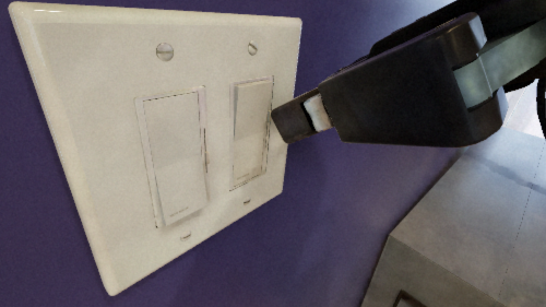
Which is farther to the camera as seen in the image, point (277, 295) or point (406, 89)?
point (277, 295)

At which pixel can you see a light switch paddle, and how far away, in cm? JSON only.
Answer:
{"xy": [166, 130], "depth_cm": 11.3}

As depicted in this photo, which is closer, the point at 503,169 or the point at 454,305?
the point at 454,305

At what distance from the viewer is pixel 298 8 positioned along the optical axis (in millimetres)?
151

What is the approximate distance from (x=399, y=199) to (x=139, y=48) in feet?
2.070

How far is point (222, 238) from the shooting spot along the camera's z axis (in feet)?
0.609

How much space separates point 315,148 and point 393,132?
0.494 ft

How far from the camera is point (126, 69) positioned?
9.4 cm

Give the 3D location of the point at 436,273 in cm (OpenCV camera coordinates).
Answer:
(36.4, 26.8, 59.3)

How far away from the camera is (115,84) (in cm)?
9.3

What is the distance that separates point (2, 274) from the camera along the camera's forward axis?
98 mm

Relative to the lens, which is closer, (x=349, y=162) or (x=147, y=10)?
(x=147, y=10)

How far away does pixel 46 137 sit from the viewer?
3.59 inches

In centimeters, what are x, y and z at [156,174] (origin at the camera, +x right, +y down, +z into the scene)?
(-5.1, 0.9, 11.8)

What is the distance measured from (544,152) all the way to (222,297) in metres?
1.508

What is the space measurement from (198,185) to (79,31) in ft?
0.261

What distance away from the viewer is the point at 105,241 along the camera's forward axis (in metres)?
0.114

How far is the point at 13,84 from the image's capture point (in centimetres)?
8.0

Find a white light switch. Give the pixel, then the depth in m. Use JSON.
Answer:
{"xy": [67, 46], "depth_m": 0.080}
